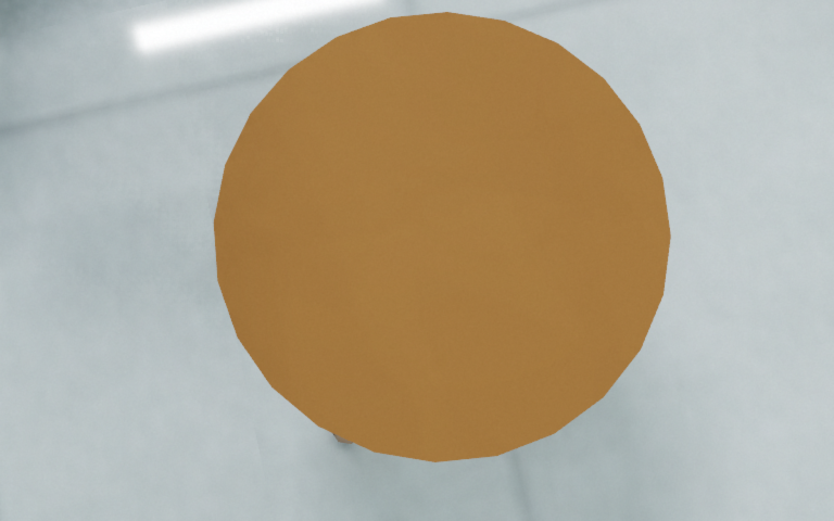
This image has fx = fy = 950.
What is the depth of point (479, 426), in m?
0.605
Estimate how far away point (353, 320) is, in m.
0.616
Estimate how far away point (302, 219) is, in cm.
62.6
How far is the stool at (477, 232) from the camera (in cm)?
62.3
